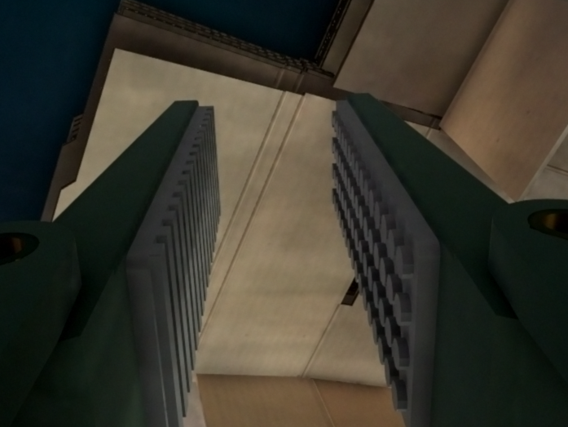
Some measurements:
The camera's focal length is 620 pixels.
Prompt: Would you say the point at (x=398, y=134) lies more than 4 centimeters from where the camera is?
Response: Yes

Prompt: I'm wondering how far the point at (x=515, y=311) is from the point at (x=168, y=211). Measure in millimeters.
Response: 37 millimeters

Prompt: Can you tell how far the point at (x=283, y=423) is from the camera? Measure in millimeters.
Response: 218 millimeters

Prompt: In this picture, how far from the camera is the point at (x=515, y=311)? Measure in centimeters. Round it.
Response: 4 centimeters

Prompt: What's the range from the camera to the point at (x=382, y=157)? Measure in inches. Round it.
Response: 3 inches

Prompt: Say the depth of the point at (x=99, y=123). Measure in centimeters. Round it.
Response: 15 centimeters

